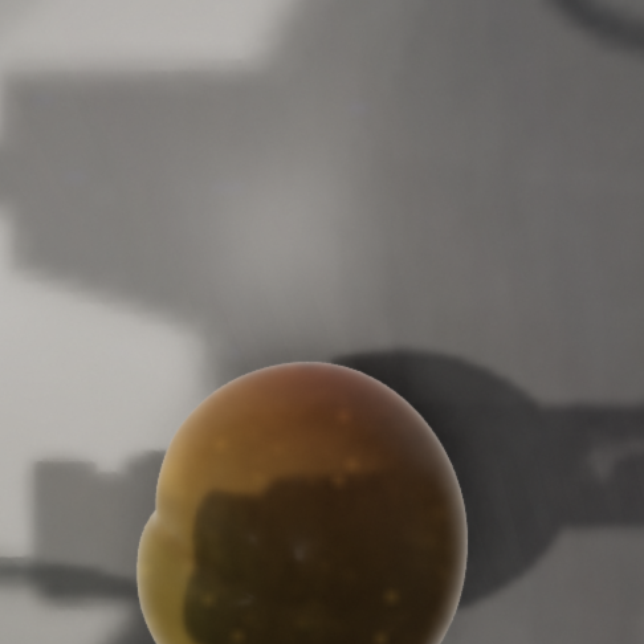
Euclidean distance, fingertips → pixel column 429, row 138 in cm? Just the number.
10.3
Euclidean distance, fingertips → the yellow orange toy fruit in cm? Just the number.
1.5
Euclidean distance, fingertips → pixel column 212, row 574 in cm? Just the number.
2.3
